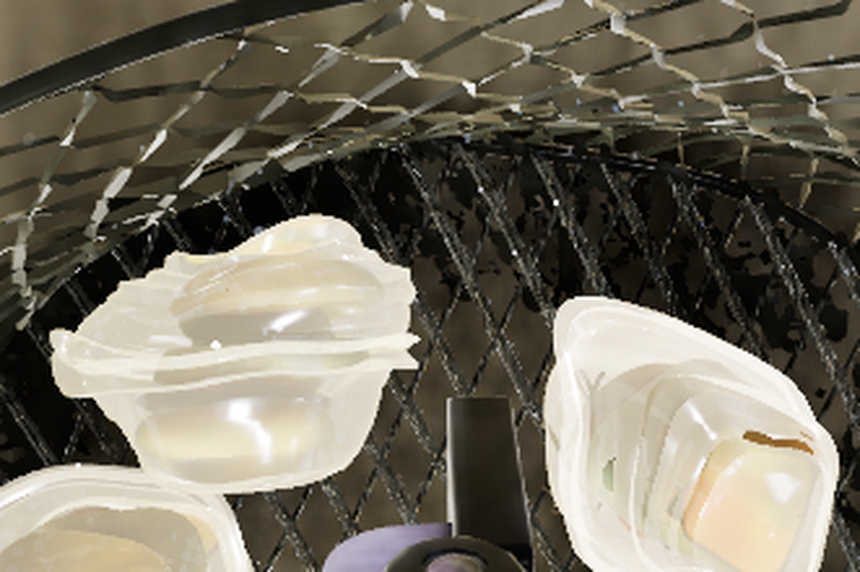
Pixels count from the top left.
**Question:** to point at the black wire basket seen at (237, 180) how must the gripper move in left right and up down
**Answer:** 2.2 inches to the left / 1.3 inches up

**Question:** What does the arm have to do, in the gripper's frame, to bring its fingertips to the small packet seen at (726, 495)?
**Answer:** 0.2 inches to the right / 0.4 inches down / 0.6 inches forward

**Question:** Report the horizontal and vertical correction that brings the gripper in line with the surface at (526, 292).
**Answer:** 0.8 inches to the left / 0.2 inches up

